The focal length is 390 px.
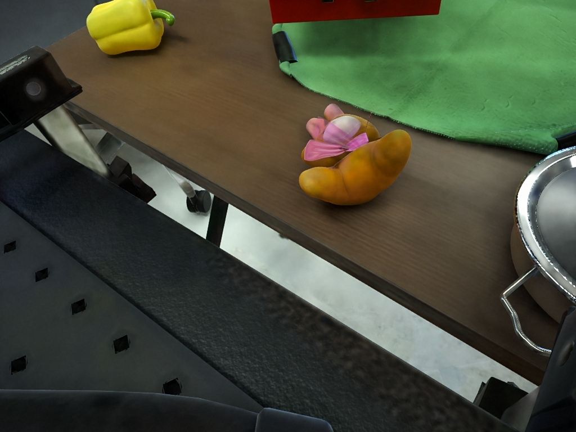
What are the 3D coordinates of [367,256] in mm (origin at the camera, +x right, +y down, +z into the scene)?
(40, 21, 195)

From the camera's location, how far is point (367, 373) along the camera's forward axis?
12.7 cm

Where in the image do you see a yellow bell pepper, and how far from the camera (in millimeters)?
[132,20], 327 millimeters

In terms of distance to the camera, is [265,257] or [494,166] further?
[265,257]

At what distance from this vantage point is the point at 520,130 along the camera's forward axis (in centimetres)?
22.3

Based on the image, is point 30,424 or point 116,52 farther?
point 116,52

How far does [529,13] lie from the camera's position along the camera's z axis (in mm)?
307

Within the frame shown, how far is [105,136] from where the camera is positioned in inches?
46.41

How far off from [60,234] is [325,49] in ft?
0.783

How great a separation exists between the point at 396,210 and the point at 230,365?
0.403ft

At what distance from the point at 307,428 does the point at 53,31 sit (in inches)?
37.36

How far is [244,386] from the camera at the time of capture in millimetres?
129

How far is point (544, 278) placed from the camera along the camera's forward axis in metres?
0.156

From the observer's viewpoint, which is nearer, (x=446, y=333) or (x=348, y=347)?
(x=348, y=347)

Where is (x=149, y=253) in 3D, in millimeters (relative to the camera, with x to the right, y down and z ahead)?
(-60, 16, 168)

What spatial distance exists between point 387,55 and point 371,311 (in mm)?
722

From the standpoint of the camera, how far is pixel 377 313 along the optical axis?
0.913m

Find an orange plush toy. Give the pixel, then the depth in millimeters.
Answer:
(346, 175), 199 millimeters

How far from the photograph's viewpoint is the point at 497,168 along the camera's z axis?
0.219m
